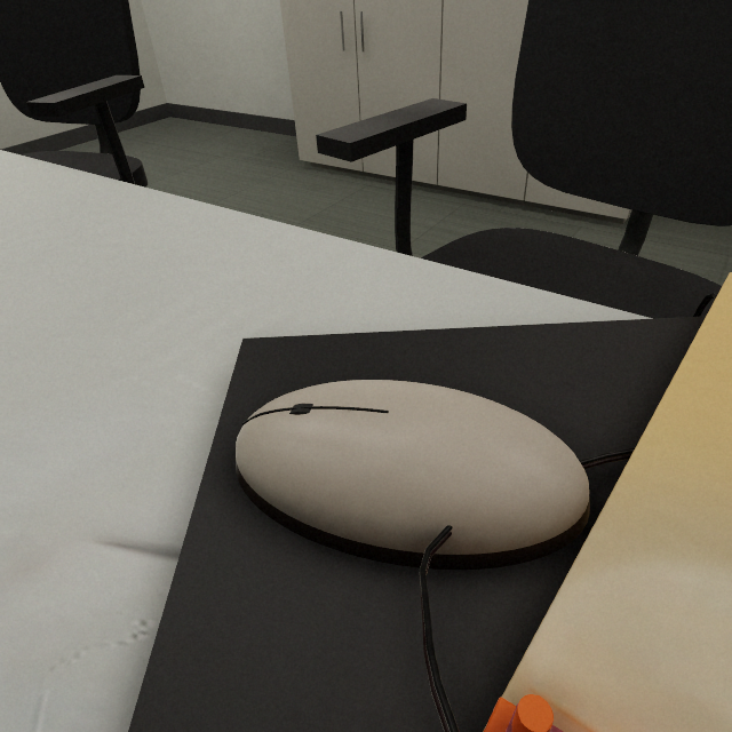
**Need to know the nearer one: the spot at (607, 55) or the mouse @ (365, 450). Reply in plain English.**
Comparing the spot at (607, 55) and the mouse @ (365, 450), the smaller distance from the camera belongs to the mouse @ (365, 450).

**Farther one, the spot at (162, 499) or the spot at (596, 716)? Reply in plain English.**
Given the spot at (162, 499) and the spot at (596, 716), the farther one from the lens is the spot at (162, 499).

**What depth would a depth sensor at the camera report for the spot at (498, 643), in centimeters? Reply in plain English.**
The estimated depth of the spot at (498, 643) from the camera is 13.6 cm.

